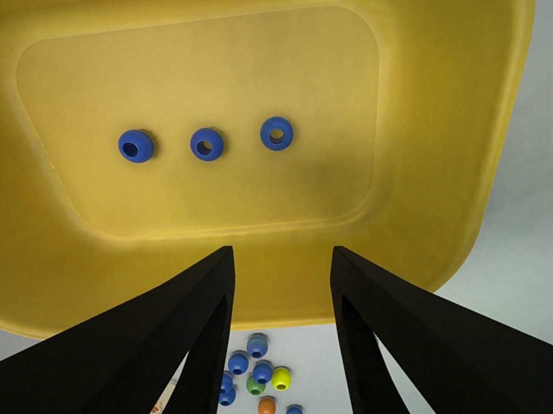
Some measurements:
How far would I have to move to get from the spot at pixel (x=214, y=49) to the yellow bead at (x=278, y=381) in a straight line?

10.5 inches

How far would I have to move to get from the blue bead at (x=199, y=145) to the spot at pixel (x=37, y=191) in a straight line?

4.3 inches

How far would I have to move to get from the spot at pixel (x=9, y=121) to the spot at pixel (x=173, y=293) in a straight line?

7.1 inches

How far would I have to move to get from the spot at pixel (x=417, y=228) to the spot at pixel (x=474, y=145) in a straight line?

2.1 inches

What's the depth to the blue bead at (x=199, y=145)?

5.9 inches

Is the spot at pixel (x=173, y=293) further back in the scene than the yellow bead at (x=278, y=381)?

No

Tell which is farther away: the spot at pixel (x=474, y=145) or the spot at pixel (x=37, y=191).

The spot at pixel (x=37, y=191)

